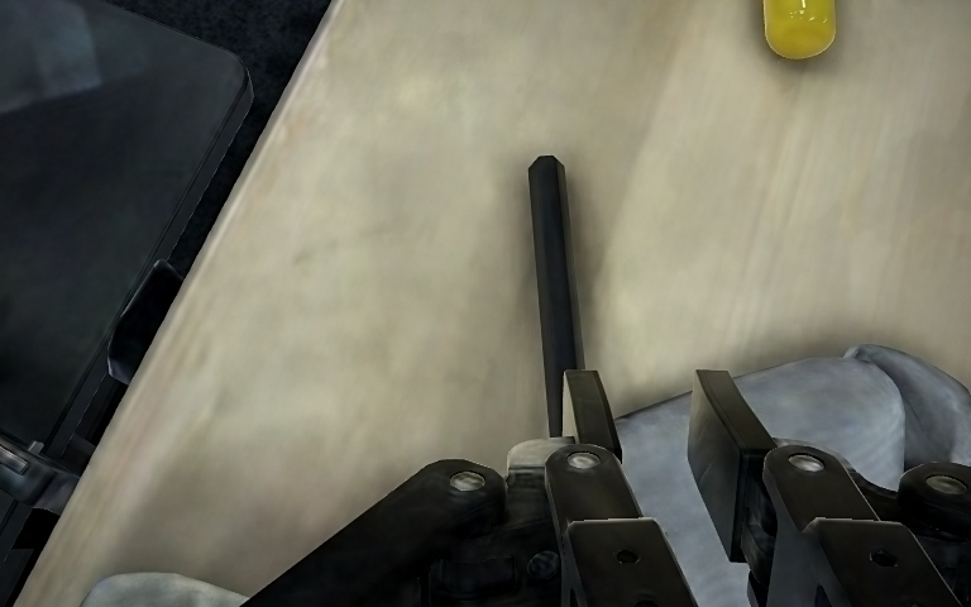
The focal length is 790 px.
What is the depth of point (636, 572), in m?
0.088
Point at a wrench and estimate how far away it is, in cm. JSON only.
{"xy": [555, 323], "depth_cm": 21.1}
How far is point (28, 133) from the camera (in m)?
0.349
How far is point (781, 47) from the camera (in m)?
0.255
